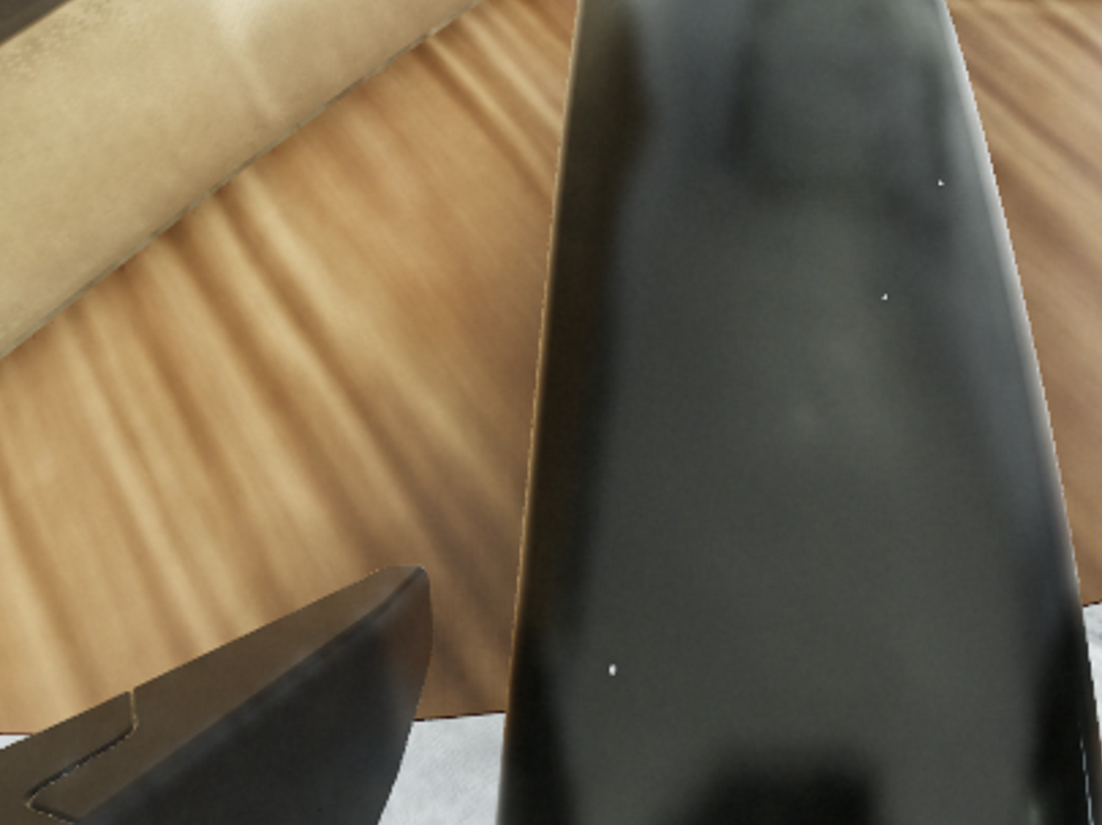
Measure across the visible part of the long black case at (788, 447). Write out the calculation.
Real span ≈ 5.9 cm
Opposite edges: (530, 447), (1055, 447)
Span in pixels = 1055 - 530 = 525 px
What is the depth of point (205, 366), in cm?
15.2
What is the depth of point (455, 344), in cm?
15.2
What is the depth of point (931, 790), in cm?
8.8
